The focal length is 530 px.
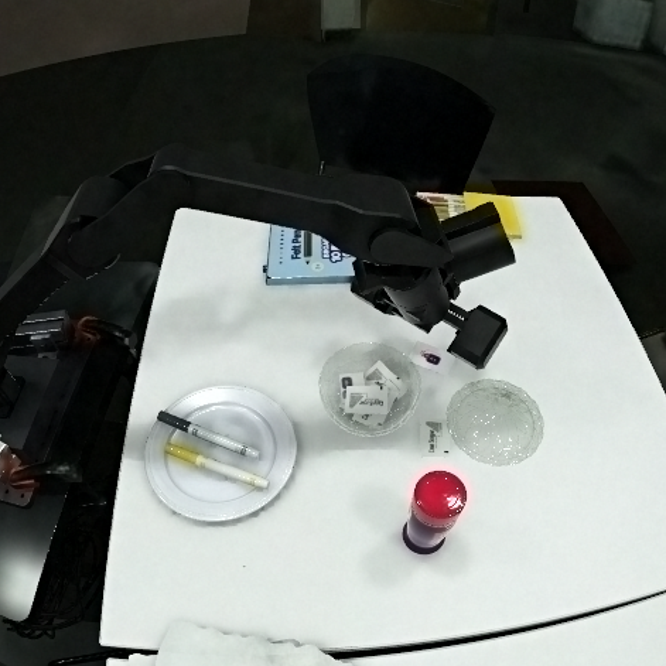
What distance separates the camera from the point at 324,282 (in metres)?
0.814

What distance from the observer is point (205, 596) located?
51.1cm

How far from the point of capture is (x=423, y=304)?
1.712 ft

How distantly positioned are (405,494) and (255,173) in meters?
0.390

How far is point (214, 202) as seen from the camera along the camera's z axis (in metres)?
0.407

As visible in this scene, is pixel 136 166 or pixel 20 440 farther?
pixel 20 440

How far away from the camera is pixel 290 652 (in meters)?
0.456

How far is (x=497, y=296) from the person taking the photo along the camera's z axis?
79.9 cm

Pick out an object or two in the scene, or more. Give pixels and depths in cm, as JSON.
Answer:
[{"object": "glass container", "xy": [362, 357], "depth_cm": 68.1}, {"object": "black chair", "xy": [430, 126], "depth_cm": 127.4}]

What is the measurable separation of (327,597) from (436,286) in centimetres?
34.1

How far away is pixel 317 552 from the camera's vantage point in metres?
0.547

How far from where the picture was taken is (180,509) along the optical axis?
56.5cm

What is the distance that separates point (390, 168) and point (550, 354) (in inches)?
32.88

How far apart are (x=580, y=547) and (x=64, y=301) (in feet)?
2.699

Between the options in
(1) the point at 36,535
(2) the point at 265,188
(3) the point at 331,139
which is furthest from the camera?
(3) the point at 331,139

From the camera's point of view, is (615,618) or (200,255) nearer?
(615,618)

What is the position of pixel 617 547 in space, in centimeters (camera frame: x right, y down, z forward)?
(33.4, 25.4, 52.9)

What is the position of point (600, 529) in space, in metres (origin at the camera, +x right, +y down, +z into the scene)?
(0.316, 0.234, 0.547)
